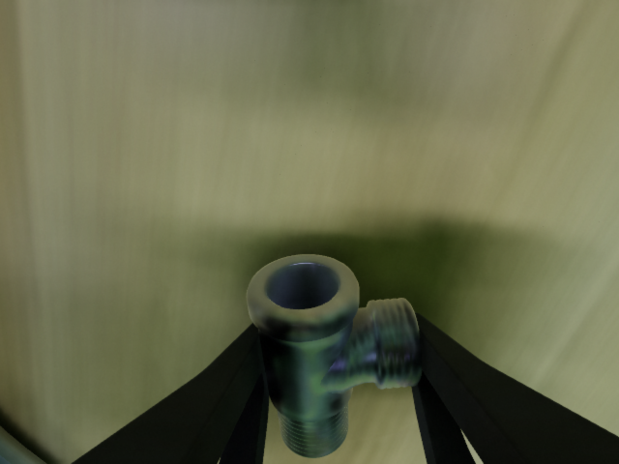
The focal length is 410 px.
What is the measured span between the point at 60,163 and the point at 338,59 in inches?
3.13

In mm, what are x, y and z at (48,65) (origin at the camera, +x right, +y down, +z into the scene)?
(-63, -41, 102)

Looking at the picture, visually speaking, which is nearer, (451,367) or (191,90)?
(451,367)

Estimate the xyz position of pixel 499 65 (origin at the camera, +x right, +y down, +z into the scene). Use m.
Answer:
(0.047, -0.041, 0.100)

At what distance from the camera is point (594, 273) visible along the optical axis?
0.126m

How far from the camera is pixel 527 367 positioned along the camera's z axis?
144 mm

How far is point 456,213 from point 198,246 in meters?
0.076

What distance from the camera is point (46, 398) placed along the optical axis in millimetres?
154

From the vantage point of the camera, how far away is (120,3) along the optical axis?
0.096 metres

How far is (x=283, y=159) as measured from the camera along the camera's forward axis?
0.365 feet

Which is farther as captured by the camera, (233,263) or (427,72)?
(233,263)

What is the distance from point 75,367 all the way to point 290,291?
9.3cm

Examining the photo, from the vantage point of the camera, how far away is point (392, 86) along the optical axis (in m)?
0.102

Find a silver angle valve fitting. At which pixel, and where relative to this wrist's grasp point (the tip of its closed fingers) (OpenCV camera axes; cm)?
[309,336], offset (-0.8, -0.7, -2.9)

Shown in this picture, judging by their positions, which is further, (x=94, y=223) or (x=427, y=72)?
(x=94, y=223)

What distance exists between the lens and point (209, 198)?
0.117 m

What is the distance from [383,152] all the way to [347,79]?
21mm

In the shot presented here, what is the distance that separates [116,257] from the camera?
0.126 m
